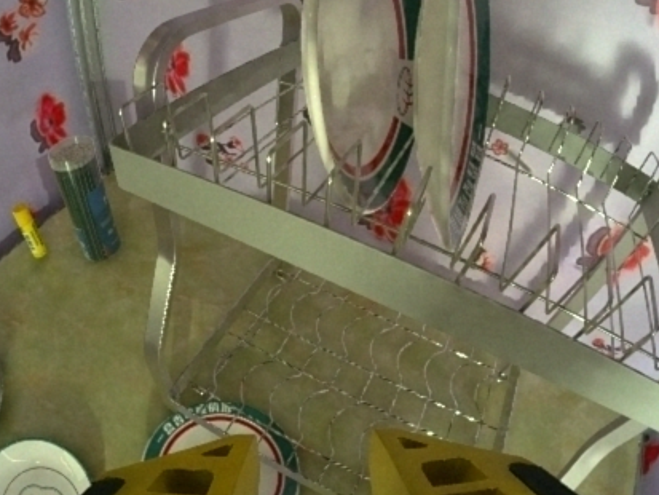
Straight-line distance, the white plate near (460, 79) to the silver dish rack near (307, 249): 0.187 m.
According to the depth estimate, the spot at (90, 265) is 0.576 m from the camera.
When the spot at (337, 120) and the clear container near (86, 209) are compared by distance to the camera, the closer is the spot at (337, 120).
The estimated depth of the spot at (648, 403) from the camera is 0.141 m.
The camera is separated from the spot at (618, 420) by 0.219 m.
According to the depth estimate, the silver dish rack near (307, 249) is 0.180 m from the camera.
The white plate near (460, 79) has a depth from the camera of 0.271 m.
